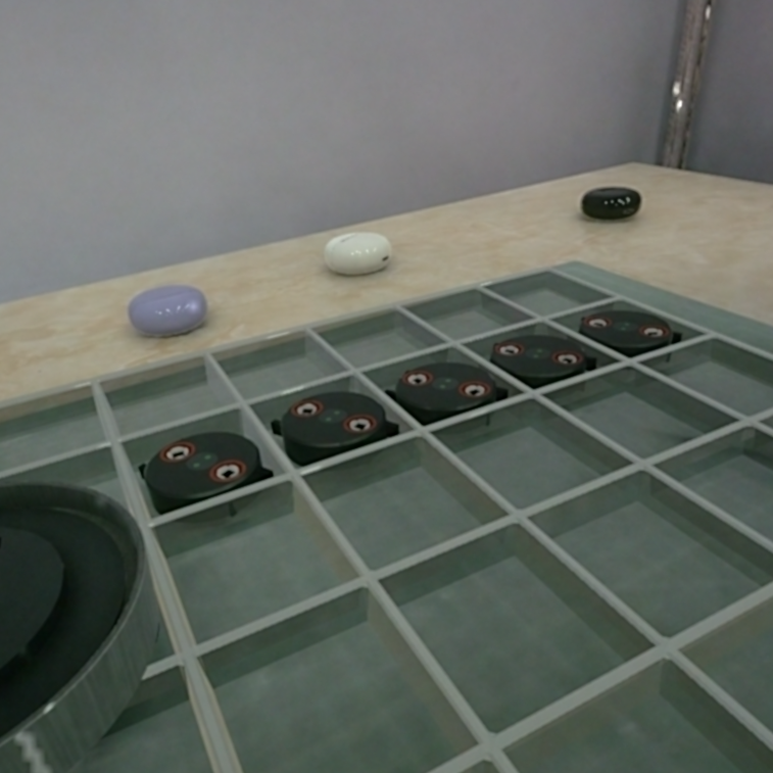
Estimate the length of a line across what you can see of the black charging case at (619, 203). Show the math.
Real size ~ 4.9 cm
Opposite edges: (580, 203), (642, 203)
Size in pixels = 642 - 580 = 62 px
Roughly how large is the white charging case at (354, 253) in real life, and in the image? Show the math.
Real size ~ 4.9 cm
Opposite edges: (324, 253), (391, 253)
Size in pixels = 391 - 324 = 67 px
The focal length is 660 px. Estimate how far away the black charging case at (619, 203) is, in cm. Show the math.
Distance = focal length * real size / size in pixels = 660 * 4.9 / 62 = 52.2 cm
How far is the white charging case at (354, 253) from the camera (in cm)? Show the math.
Distance = focal length * real size / size in pixels = 660 * 4.9 / 67 = 48.3 cm
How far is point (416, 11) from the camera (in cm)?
56.4
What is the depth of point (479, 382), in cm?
29.5
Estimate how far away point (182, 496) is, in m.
0.240
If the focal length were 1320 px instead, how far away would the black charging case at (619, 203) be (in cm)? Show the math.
Distance = focal length * real size / size in pixels = 1320 * 4.9 / 62 = 104.3 cm
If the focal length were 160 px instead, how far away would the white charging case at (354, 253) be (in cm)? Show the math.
Distance = focal length * real size / size in pixels = 160 * 4.9 / 67 = 11.7 cm
